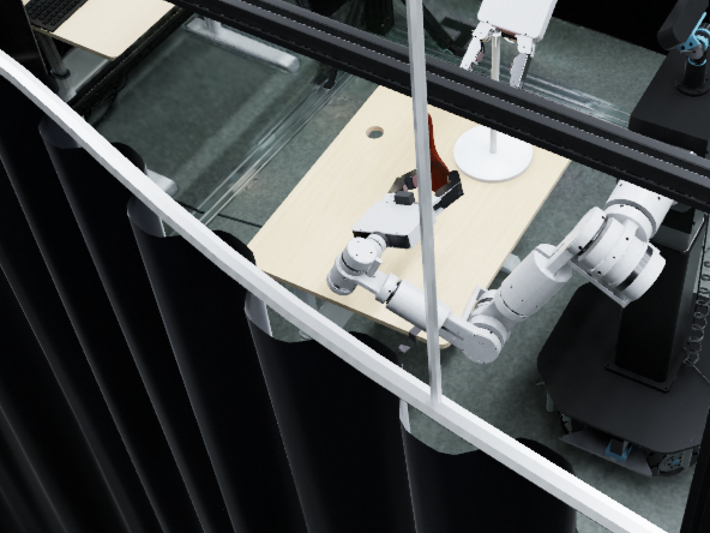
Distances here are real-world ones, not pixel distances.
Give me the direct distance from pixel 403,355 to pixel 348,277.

Looks like 3.7 ft.

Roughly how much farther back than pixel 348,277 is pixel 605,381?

Close to 2.2 ft.

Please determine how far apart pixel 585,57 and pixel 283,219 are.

Roughly 5.6 ft.

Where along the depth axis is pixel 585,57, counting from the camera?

Roughly 14.7 ft from the viewpoint.

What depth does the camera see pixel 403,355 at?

I'd estimate 12.1 ft.

